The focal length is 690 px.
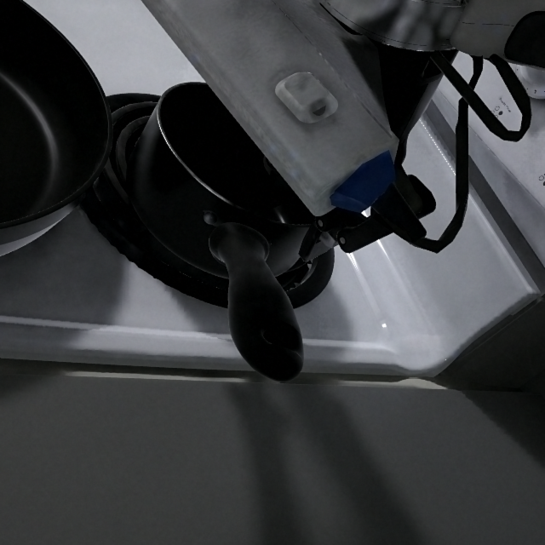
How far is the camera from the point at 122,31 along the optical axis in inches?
25.83

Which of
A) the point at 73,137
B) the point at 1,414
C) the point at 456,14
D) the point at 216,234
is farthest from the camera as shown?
the point at 73,137

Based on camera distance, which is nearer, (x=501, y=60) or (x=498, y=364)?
(x=501, y=60)

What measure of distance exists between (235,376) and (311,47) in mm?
239

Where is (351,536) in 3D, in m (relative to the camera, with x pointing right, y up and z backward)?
(0.046, -0.153, -0.400)

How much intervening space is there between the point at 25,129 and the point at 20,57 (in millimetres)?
63

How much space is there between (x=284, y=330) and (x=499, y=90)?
1.093 ft

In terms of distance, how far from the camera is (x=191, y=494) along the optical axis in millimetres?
364

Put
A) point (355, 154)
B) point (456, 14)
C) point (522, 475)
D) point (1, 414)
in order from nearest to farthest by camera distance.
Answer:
point (355, 154) → point (456, 14) → point (1, 414) → point (522, 475)

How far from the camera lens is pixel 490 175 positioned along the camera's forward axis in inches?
21.35

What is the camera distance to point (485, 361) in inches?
21.93

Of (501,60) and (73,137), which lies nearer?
(501,60)

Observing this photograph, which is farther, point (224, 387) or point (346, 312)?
point (346, 312)

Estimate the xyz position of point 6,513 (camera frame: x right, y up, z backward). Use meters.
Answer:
(-0.119, -0.108, -0.309)

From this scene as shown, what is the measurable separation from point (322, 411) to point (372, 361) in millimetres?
70

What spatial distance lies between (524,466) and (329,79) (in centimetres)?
39.5

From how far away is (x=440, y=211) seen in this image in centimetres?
58.0

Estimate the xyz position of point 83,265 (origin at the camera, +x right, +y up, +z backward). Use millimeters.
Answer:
(-119, 5, -435)

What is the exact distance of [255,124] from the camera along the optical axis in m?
0.25

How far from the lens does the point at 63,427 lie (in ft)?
1.15

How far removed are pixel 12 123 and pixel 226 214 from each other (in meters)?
0.16

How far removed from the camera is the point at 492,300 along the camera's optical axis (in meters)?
0.53

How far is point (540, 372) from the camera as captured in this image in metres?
0.62
